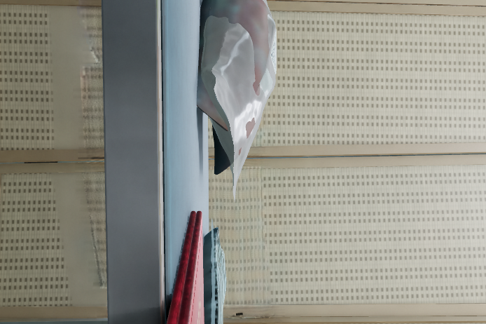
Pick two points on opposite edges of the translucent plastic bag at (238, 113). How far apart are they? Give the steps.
True size ≈ 18.4 cm
Opposite edges: (238, 23), (238, 178)
Size in pixels = 178 - 23 = 155 px
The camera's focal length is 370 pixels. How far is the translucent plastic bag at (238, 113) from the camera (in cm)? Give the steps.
Depth = focal length * true size / size in pixels = 370 * 18.4 / 155 = 43.9 cm
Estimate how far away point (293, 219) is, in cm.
117.6
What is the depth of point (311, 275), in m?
1.164
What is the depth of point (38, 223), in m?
1.161
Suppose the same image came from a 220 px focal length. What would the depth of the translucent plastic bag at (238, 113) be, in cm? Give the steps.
Depth = focal length * true size / size in pixels = 220 * 18.4 / 155 = 26.1 cm
